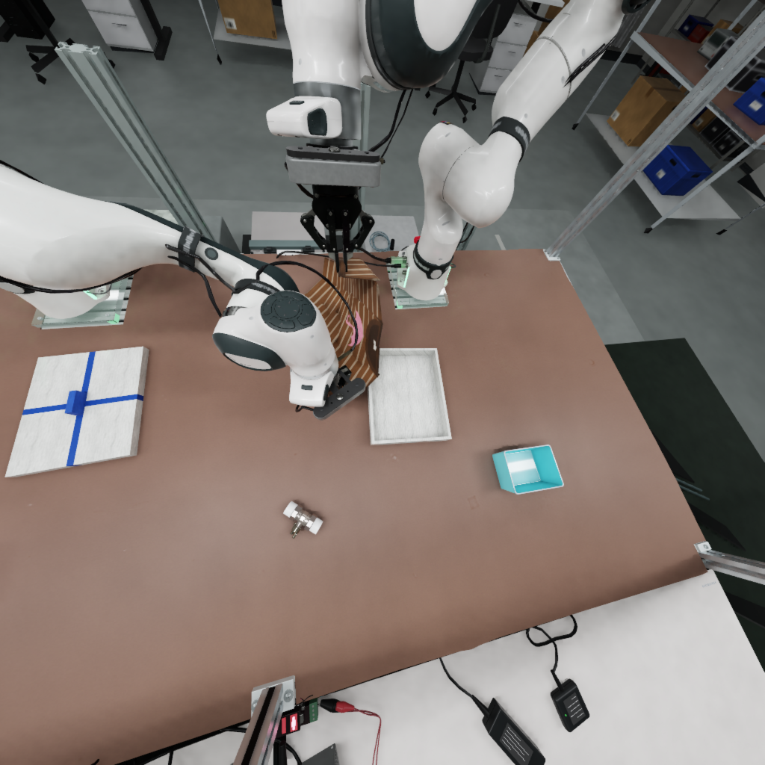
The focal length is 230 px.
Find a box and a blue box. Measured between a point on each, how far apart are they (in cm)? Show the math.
Box: pixel (417, 386), depth ≈ 73.3 cm
Blue box: pixel (521, 473), depth ≈ 68.3 cm
Gap in the image plane ≈ 39.0 cm
Depth gap = 73.3 − 68.3 = 5.0 cm
Distance = √(gap in the image plane² + depth gap²) = √(39.0² + 5.0²) = 39.3 cm
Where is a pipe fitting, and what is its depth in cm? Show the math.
Pixel: (299, 515)
Edge pixels: (283, 512), (315, 534)
Size in the image = √((315 − 283)² + (534 − 512)²) = 39 px
Real size ≈ 9.2 cm
Depth = focal length × real size ÷ size in the image = 230 × 9.2 ÷ 39 = 54.3 cm
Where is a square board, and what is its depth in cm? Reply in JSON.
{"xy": [109, 392], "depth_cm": 60.0}
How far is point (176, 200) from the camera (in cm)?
82.3
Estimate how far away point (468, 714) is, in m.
0.503
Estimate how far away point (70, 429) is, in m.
0.562
